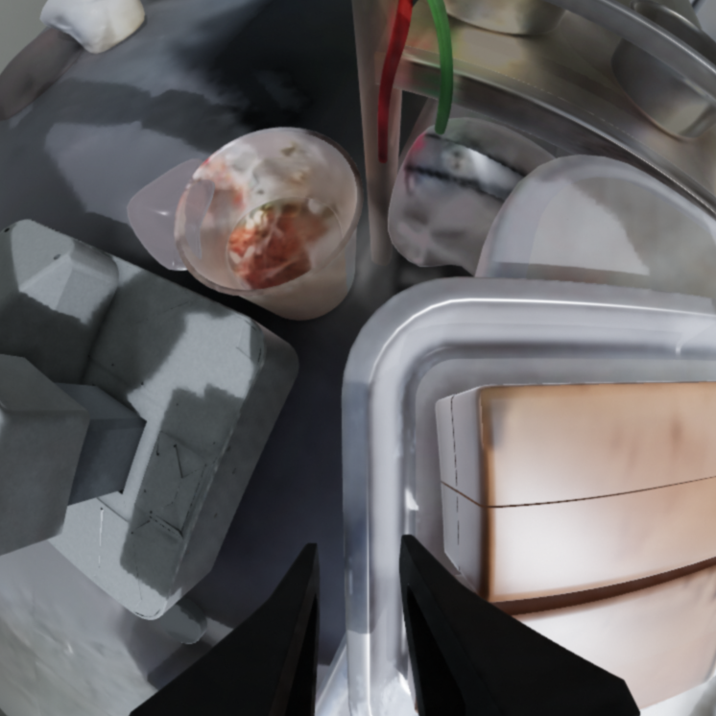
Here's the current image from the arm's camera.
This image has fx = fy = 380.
**Question:** In terms of distance to the camera, which is greater: the spot at 678,131 or the spot at 583,370?
**Answer:** spot at 678,131

**Question:** If I'm looking through this camera, how far away is the brown rectangular block at 618,452? (Unit: centimeters)
**Answer:** 7.6

**Question:** how far away is the spot at 637,255 from the camera in this shot
(Unit: centimeters)
**Answer:** 13.5

**Question:** Distance of the spot at 403,512 from the lens? (Unit: centimeters)
**Answer:** 12.2

**Question:** ok so the spot at 640,674 and the spot at 21,399, which one is further away from the camera in this shot
**Answer:** spot at 21,399

**Question:** Estimate how far the spot at 403,512 lies from the spot at 637,255 in the physical scene. (Unit: centimeters)
**Answer:** 15.0

**Question:** I need to know if the spot at 349,256 is closer than 100 cm to the camera.
**Answer:** Yep.

